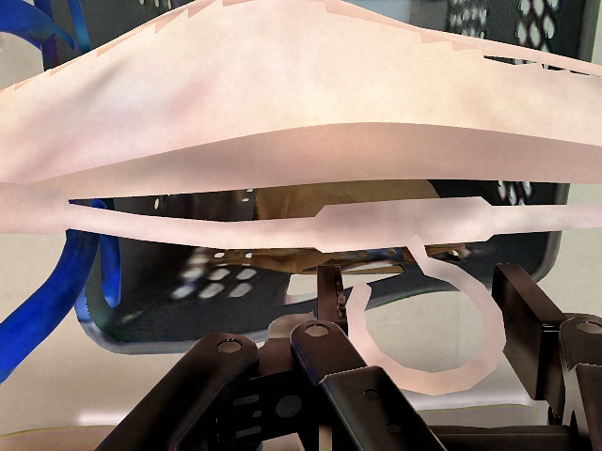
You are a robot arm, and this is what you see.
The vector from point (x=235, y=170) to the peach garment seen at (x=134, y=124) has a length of 0.036 m.
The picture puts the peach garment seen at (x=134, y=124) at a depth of 0.188 m.
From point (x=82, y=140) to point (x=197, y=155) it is 0.038 m.
